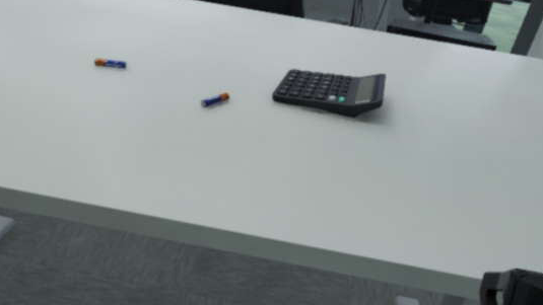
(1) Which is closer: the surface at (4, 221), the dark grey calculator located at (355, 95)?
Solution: the dark grey calculator located at (355, 95)
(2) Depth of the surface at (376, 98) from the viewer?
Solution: 0.571 m
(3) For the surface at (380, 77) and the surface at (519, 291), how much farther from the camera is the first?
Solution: 0.472 m
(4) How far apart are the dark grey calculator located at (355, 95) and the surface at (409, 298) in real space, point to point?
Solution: 0.937 m
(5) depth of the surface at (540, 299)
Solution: 0.165 m
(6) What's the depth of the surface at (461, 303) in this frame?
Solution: 0.839 m
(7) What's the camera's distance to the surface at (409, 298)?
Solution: 1.303 m
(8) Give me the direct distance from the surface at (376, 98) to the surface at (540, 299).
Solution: 0.428 m
